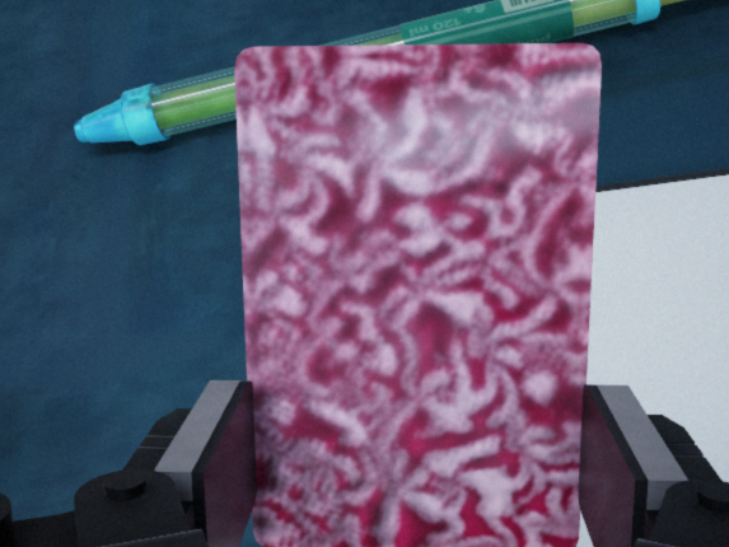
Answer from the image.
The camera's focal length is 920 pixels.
Q1. Say the depth of the card at (x=440, y=330).
(a) 14.9 cm (b) 5.1 cm (c) 25.4 cm (d) 8.8 cm
A1. (a) 14.9 cm

Q2. Give the depth of the surface at (x=229, y=475) relative to the camera.
(a) 22.7 cm (b) 13.4 cm
A2. (b) 13.4 cm

Q3. How far off is the surface at (x=504, y=242) from whoever took this picture?
(a) 3.1 cm (b) 6.7 cm (c) 14.5 cm
A3. (c) 14.5 cm

Q4. Now determine: the surface at (x=407, y=505) or the surface at (x=697, y=458), which is farther from the camera?
(a) the surface at (x=697, y=458) (b) the surface at (x=407, y=505)
A4. (b) the surface at (x=407, y=505)

